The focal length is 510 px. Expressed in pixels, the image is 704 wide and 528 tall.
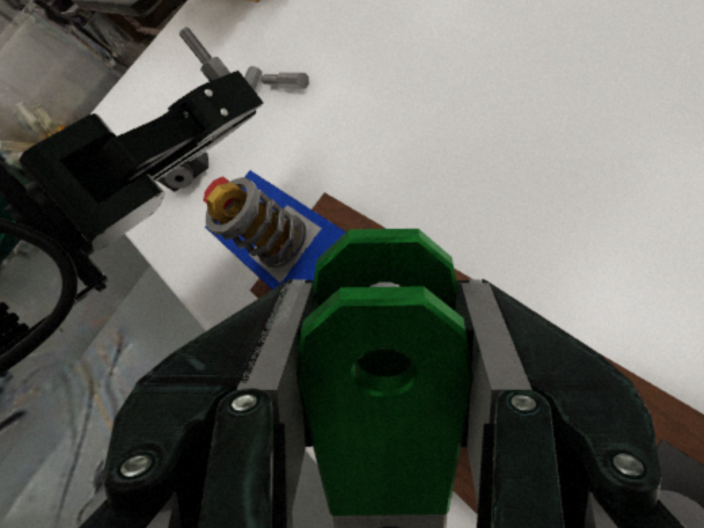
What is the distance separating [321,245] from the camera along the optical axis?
0.255 meters

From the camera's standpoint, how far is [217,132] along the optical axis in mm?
326

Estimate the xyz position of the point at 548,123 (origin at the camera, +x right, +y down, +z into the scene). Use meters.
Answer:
(0.121, -0.086, 0.297)

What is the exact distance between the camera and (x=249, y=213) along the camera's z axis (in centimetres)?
23.4

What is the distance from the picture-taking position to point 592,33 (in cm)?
30.6

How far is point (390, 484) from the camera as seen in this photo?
0.111 meters

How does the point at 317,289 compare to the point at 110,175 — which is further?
the point at 110,175

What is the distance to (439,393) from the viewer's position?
0.095 meters

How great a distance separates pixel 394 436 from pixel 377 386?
1.2cm

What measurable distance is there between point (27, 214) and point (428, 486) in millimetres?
265

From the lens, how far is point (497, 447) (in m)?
0.067

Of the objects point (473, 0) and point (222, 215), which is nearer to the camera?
point (222, 215)

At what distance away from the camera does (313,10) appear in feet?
1.694

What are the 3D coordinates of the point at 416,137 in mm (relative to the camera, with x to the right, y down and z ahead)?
(48, -91, 355)

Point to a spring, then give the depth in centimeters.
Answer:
[271,261], 26.5 centimeters

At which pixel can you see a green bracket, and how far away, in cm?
(402, 348), 8.9 cm

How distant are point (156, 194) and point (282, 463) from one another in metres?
0.250

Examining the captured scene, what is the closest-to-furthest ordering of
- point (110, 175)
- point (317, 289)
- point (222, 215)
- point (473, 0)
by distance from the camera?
point (317, 289) < point (222, 215) < point (110, 175) < point (473, 0)
